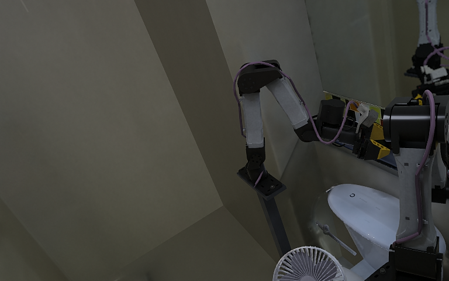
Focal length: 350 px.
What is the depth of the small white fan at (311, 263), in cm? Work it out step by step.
Real size ≈ 18.7 cm
Endpoints: (277, 263), (339, 263)
Size in the image = 339 − 277 = 62 px
Distance from the camera = focal length × real size / size in the image = 350 × 18.7 / 62 = 105.6 cm
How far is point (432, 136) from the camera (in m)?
0.543
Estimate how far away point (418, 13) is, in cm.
88.8
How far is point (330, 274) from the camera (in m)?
1.023
